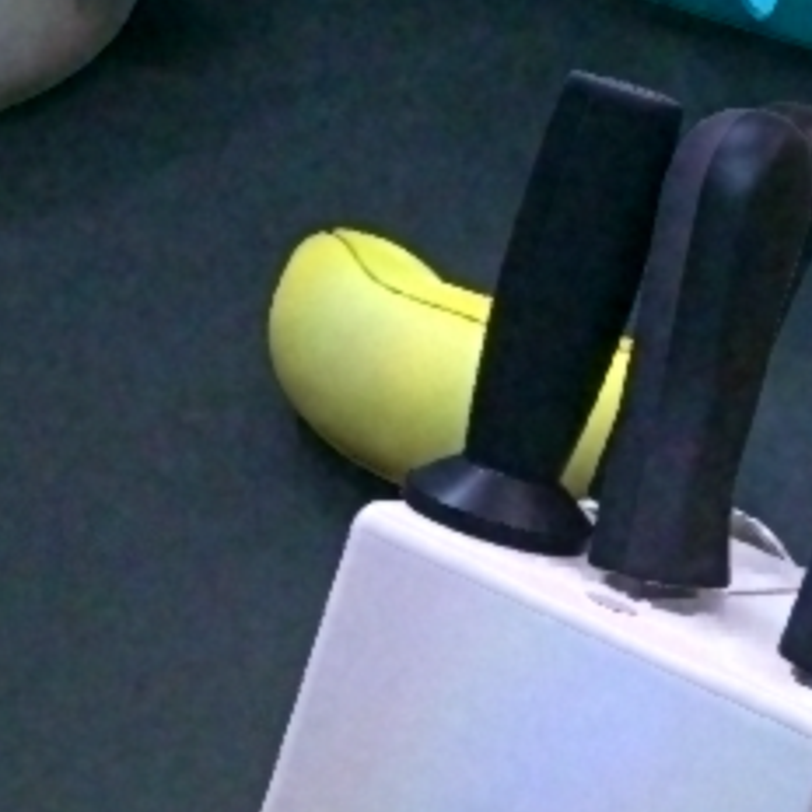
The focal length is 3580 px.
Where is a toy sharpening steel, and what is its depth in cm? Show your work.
Location: (572, 292)
Edges: (487, 541), (638, 87)
Apparent size = sqrt((638 - 487)**2 + (541 - 87)**2) = 478 px
Physical size ~ 5.4 cm
Depth = focal length * physical size / apparent size = 3580 * 5.4 / 478 = 40.4 cm
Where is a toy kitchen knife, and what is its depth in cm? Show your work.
Location: (722, 222)
Edges: (634, 341), (766, 368)
Apparent size = sqrt((766 - 634)**2 + (368 - 341)**2) = 135 px
Physical size ~ 1.5 cm
Depth = focal length * physical size / apparent size = 3580 * 1.5 / 135 = 39.8 cm
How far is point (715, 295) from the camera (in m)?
0.396
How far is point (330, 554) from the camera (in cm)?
62.6
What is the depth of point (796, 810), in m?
0.379
